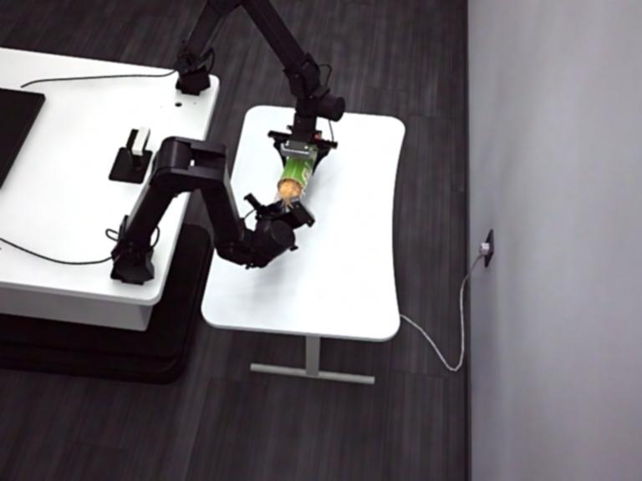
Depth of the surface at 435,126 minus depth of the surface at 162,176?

Depth difference is 1.65 m.

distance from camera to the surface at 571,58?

About 1.36 m.

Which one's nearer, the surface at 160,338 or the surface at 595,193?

The nearer one is the surface at 595,193.

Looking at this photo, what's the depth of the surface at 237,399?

Close to 2.03 m.

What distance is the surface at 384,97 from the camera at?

Looks like 2.85 m.

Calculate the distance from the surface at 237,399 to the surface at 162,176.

~1.12 m

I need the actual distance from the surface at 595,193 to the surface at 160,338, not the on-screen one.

I'd say 1.33 m.

